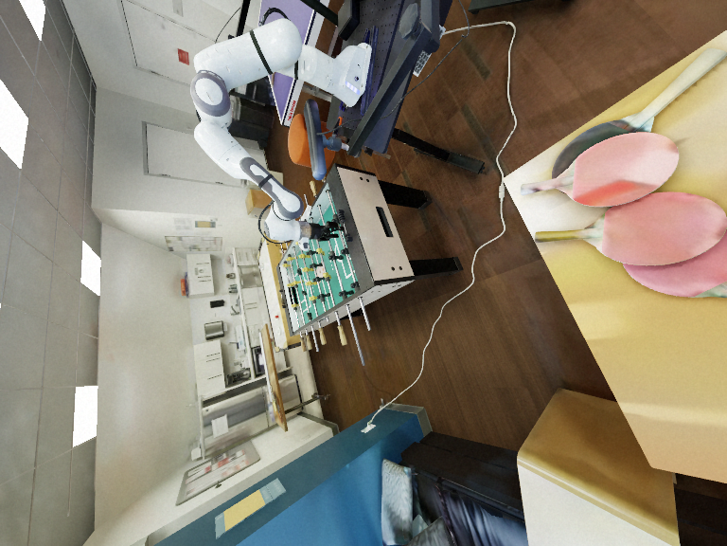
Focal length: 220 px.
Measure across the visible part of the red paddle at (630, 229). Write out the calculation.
Real size ≈ 12.9 cm
Edge pixels: (630, 202), (630, 264)
Size in pixels = 264 - 202 = 62 px
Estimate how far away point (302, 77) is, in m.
0.867
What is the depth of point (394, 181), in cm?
199.4
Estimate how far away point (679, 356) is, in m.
0.427
